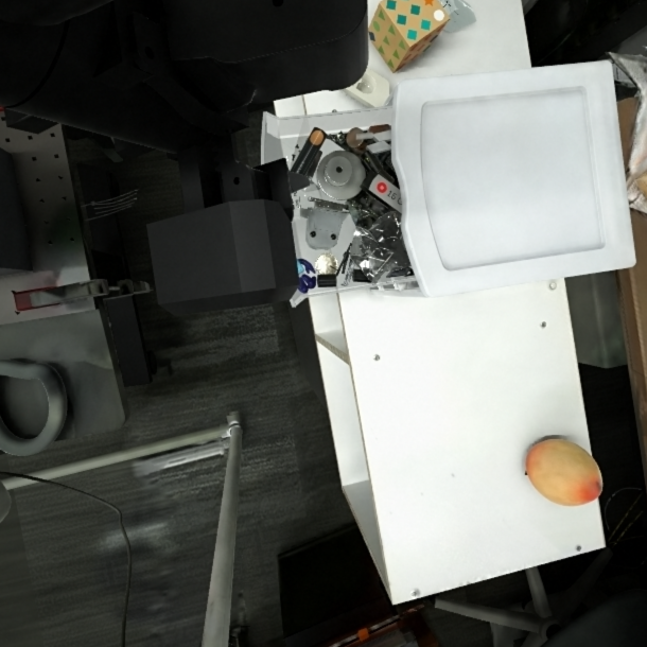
Operator: The metal pulley located at (345, 168) or the surface at (248, 40), which one's closer?
a. the metal pulley located at (345, 168)
b. the surface at (248, 40)
Robot: b
Operator: Which of these two is further from the camera: the grey plug located at (330, 225), the tan patterned box located at (412, 9)?
a. the grey plug
b. the tan patterned box
Robot: b
Operator: Between the surface at (302, 434) and the surface at (27, 330), which is at greater depth?
a. the surface at (27, 330)
b. the surface at (302, 434)
Robot: b
Operator: Depth estimate for the surface at (588, 172), please.
a. 37.5cm
b. 62.3cm
Robot: a
Operator: Is the surface at (305, 241) less than 70cm from the camera?
a. Yes
b. No
Robot: a
Operator: Compute the depth of the surface at (134, 460) in camera coordinates.
a. 83.1cm
b. 131.8cm
Robot: b
Operator: What depth does the camera see the surface at (82, 483) at?
a. 74.3cm
b. 129.8cm
Robot: b
